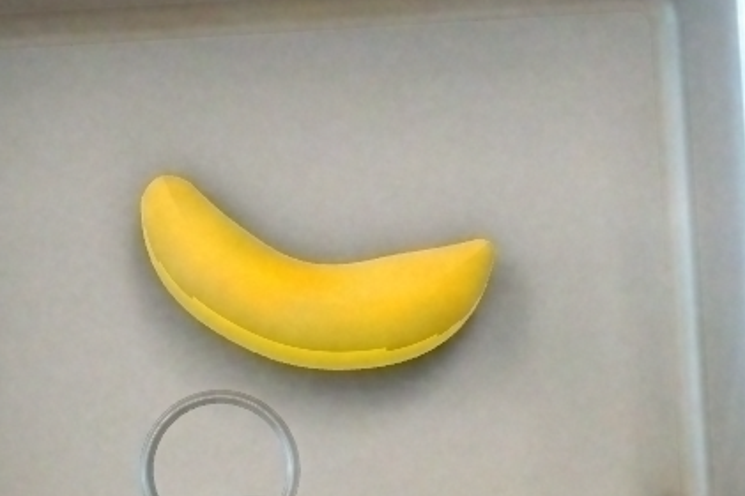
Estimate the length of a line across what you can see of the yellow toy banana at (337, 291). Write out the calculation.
Real size ≈ 7.8 cm
Edges: (148, 253), (468, 318)
Apparent size = √((468 − 148)² + (318 − 253)²) = 327 px
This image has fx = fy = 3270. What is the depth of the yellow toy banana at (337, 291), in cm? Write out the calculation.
Depth = focal length × real size ÷ apparent size = 3270 × 7.8 ÷ 327 = 78.0 cm
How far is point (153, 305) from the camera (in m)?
0.803
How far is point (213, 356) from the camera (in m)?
0.803
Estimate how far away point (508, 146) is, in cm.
81.0
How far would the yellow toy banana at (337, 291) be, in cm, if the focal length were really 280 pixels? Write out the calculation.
Depth = focal length × real size ÷ apparent size = 280 × 7.8 ÷ 327 = 6.7 cm
